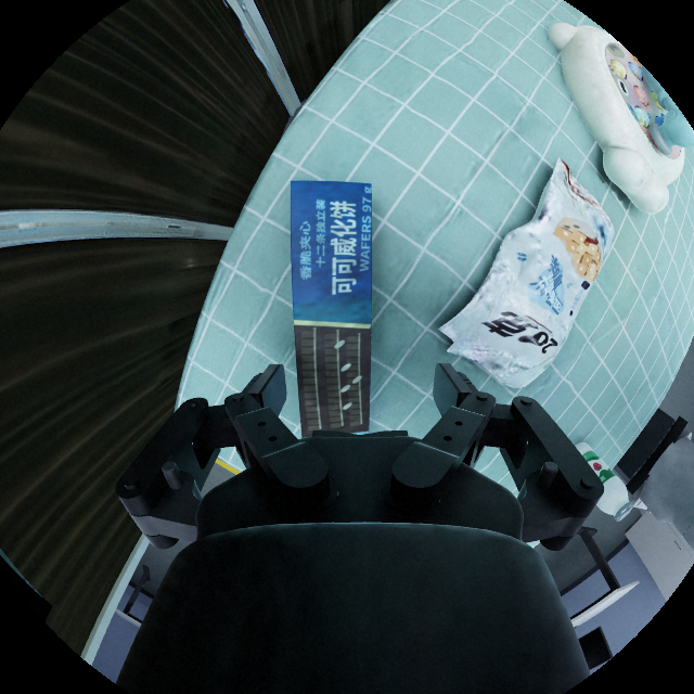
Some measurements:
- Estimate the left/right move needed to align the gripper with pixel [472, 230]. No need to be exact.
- 9 centimetres to the right
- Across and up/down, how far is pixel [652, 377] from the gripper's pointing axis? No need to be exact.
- 41 centimetres to the right, 4 centimetres down
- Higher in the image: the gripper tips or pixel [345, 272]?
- pixel [345, 272]
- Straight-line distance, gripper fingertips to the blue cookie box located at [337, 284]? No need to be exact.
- 6 centimetres
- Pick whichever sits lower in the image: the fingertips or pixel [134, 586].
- pixel [134, 586]
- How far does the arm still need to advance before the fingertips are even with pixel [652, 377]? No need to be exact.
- 7 centimetres
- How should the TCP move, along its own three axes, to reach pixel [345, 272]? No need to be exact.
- 1 centimetre to the left, 5 centimetres up, 3 centimetres forward
